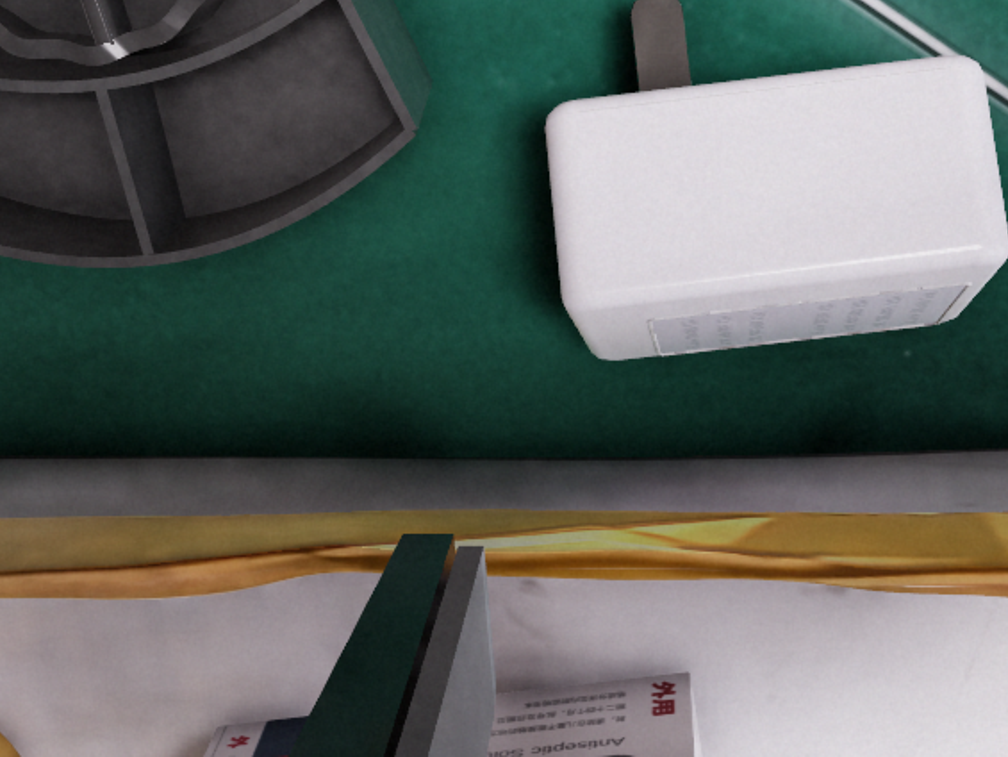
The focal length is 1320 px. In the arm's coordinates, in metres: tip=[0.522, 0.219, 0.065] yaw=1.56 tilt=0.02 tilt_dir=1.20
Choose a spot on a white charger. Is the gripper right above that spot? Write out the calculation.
White charger: at (698, 229)
Spot straight below the gripper: (757, 334)
Error right in the image ≈ -0.008 m
Error up in the image ≈ 0.020 m
Image right, in the arm's axes = (cos(yaw), sin(yaw)) = (cos(1.56), sin(1.56)) = (0.011, 1.000)
Image up, in the arm's axes = (-sin(yaw), cos(yaw)) = (-1.000, 0.011)
Move = error right × image right + error up × image up = -0.008 × (0.011, 1.000) + 0.020 × (-1.000, 0.011) = (-0.020, -0.008) m
New position = tip + move = (0.522, 0.219) + (-0.020, -0.008) = (0.502, 0.211) m
Distance to move = √((-0.020)² + (-0.008)²) = 0.022 m
Lined up (within 0.02 m)? 0.022 ≥ 0.02, so no
